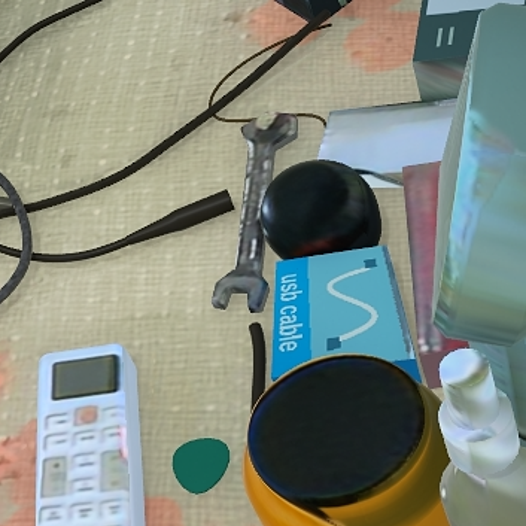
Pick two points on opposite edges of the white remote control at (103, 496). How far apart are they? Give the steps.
Actual size ≈ 4.5 cm
Edges: (36, 496), (144, 496)
Size in pixels = 144 − 36 = 108 px
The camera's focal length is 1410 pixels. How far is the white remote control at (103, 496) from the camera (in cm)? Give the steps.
Depth = focal length × actual size / size in pixels = 1410 × 4.5 / 108 = 58.8 cm
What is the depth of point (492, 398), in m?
0.43
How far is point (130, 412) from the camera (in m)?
0.61
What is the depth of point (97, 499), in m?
0.58
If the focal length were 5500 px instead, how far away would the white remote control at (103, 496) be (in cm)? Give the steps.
Depth = focal length × actual size / size in pixels = 5500 × 4.5 / 108 = 229.2 cm
